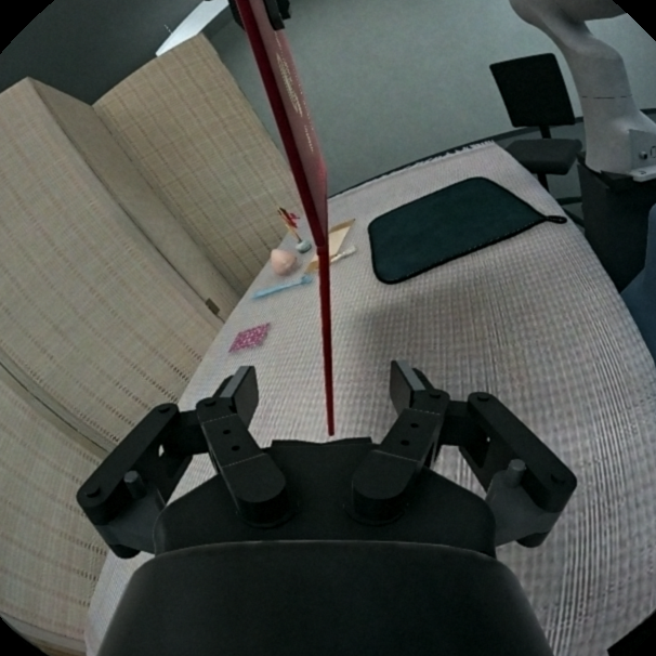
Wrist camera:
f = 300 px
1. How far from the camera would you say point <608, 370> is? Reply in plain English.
The camera sees point <608, 370> at a depth of 18.1cm.
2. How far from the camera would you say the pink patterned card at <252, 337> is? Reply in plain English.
The camera sees the pink patterned card at <252, 337> at a depth of 56.5cm.
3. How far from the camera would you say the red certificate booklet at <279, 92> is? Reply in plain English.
The camera sees the red certificate booklet at <279, 92> at a depth of 8.8cm.
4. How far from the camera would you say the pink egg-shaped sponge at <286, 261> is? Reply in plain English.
The camera sees the pink egg-shaped sponge at <286, 261> at a depth of 68.4cm.
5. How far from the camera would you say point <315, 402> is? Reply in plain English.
The camera sees point <315, 402> at a depth of 35.9cm.
